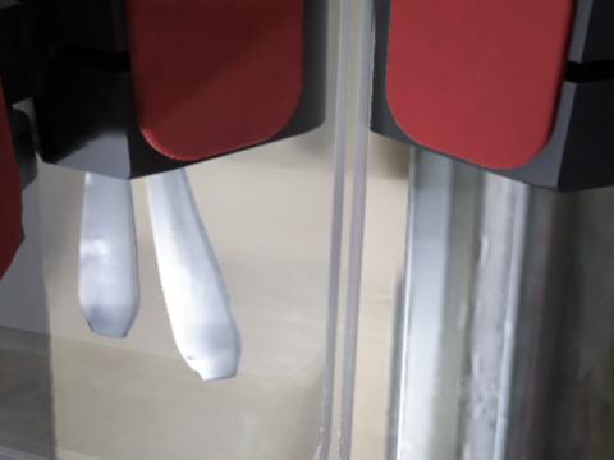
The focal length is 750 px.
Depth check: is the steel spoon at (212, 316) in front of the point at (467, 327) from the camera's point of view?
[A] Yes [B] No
[A] Yes
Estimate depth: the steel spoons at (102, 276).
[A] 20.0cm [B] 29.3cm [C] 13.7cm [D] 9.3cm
[A] 20.0cm
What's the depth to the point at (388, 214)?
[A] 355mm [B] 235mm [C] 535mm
[B] 235mm
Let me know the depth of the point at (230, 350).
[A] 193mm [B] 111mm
[A] 193mm
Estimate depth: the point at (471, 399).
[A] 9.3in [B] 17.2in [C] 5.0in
[A] 9.3in
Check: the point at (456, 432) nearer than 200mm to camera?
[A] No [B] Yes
[A] No
